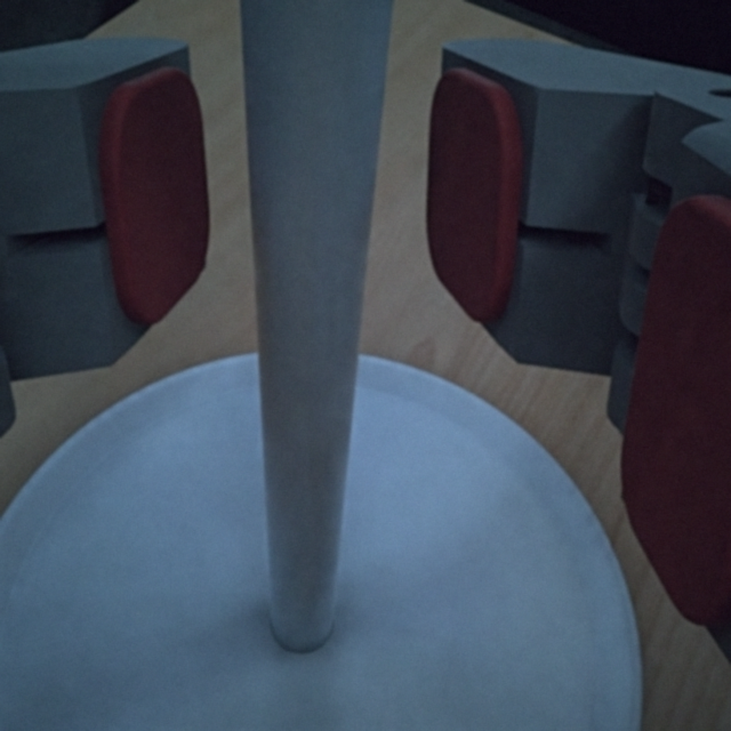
**What's the camera's distance to the surface at x=419, y=160 (centimetres)? Roughly is fine. Say it as you would aloud.**
Forty-one centimetres

**Quick one: depth of the surface at x=386, y=517 (centimetres)? Roughly is fine. Say it as you would aloud.**
Twenty-nine centimetres

**Estimate depth: the surface at x=316, y=362. I need it in centimetres. Roughly is fine. Say it as you would aloud.**
Fifteen centimetres

**In three-dimensional space, how far apart are the surface at x=290, y=211 and the surface at x=386, y=517 (centimetres)? Roughly is fine. Say it as you would aloud.**
Eighteen centimetres

**How far is the surface at x=380, y=27 from where the picture was taken (centimetres)? Roughly is fine. Say it as you would aloud.**
Ten centimetres

**What distance separates the surface at x=15, y=94 from the surface at x=419, y=160 (centimetres)? Roughly is fine. Say it as you would aloud.**
Thirty-three centimetres

**Give an estimate of the distance between the surface at x=316, y=362 and the surface at x=457, y=268. I need it in centimetres. Roughly is fine. Say it as you would aloud.**
Four centimetres

**Quick one: the surface at x=290, y=211 or the surface at x=15, y=94, which is farther out from the camera?**
The surface at x=290, y=211

